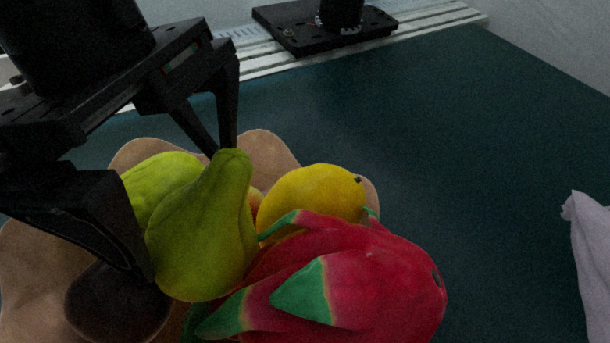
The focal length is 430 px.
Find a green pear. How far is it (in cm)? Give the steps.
Location: (208, 225)
Endpoints: (197, 178), (205, 301)
Size in pixels = sqrt((205 - 197)^2 + (301 - 178)^2) = 123 px
Actual size: about 6.6 cm
Distance from the camera = focal length * actual size / size in pixels = 430 * 6.6 / 123 = 23.1 cm
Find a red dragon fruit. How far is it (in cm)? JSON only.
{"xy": [358, 287], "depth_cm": 19.5}
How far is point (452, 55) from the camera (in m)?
0.657
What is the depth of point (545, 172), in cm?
47.4
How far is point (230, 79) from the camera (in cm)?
24.6
